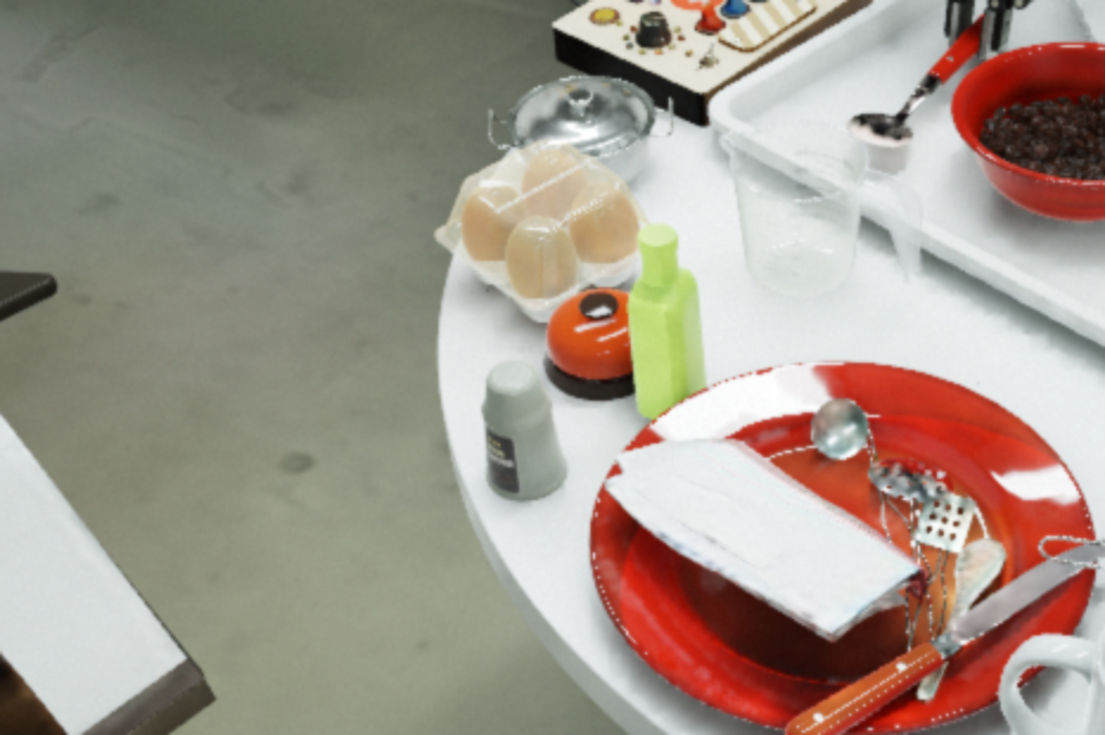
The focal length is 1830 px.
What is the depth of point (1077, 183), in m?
1.087
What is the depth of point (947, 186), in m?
1.189
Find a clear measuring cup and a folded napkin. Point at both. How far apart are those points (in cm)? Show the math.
Clear measuring cup: at (809, 169), depth ~ 113.1 cm
Folded napkin: at (831, 558), depth ~ 89.7 cm
Offset in the image plane ~ 20.8 cm
Depth offset = 113.1 - 89.7 = 23.4 cm
Distance = sqrt(offset in the image plane**2 + depth offset**2) = sqrt(20.8**2 + 23.4**2) = 31.3 cm
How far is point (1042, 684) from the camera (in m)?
0.884
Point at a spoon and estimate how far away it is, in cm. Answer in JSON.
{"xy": [947, 65], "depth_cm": 125.4}
